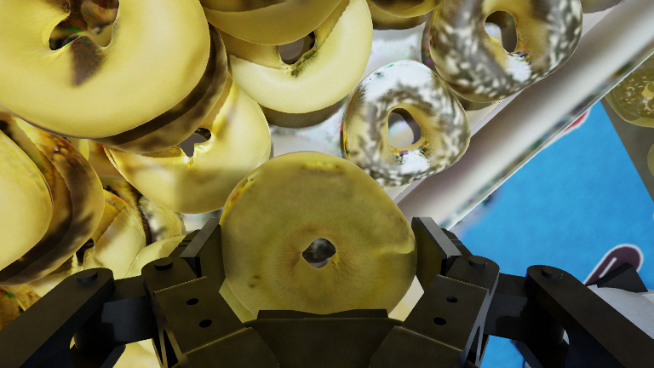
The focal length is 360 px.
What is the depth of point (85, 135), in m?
0.119
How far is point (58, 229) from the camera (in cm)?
14.3
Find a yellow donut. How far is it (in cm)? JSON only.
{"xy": [268, 255], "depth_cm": 13.3}
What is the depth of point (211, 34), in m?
0.135
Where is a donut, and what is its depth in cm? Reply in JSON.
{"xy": [413, 159], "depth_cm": 19.5}
